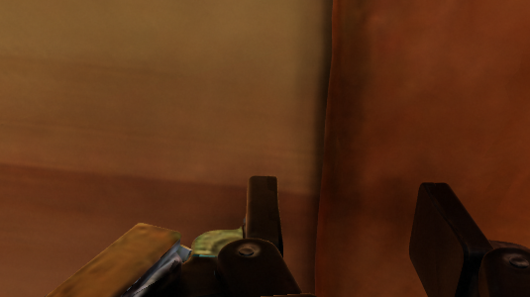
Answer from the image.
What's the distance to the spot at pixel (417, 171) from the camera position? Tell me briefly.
17.6 cm.
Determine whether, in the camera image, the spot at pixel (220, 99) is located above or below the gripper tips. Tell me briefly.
In the camera image, the spot at pixel (220, 99) is above the gripper tips.
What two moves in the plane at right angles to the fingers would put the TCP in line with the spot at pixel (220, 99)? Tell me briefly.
3.3 cm left and 2.4 cm up, then it's aligned.
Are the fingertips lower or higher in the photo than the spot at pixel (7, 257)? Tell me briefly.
The fingertips are higher in the photo.
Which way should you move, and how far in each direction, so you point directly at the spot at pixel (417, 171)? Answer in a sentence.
Correction is 2.1 cm right and 0.6 cm up.
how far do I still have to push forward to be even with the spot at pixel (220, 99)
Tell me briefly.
1.7 cm or so.
